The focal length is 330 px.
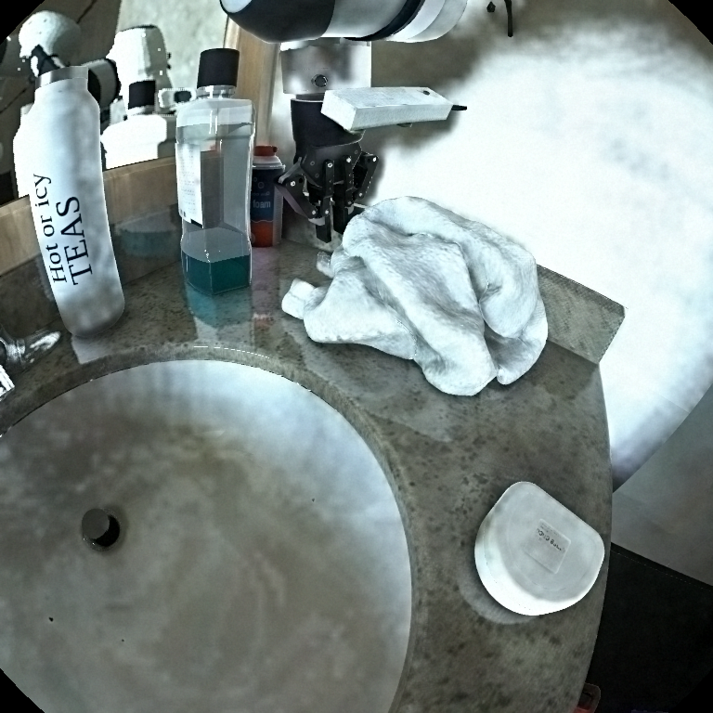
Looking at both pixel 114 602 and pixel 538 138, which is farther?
pixel 538 138

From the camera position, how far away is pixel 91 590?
0.180 m

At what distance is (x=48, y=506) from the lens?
208 mm

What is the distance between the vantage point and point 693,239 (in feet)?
0.668

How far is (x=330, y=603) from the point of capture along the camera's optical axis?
0.648ft

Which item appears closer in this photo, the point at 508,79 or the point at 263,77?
the point at 508,79

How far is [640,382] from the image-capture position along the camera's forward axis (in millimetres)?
312

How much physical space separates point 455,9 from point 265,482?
1.394 feet

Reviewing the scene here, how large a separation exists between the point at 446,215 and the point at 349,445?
227 millimetres

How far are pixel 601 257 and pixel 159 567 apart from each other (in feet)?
1.843

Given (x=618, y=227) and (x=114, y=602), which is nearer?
(x=114, y=602)

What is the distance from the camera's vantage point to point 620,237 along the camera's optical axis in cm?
26.0

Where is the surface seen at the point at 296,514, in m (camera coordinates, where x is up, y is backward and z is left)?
(-0.138, -0.259, 0.052)

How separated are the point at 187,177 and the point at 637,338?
532 mm

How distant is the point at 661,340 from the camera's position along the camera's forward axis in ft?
0.902

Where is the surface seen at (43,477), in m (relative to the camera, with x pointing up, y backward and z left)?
(-0.122, -0.204, 0.316)

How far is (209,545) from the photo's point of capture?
0.250 meters
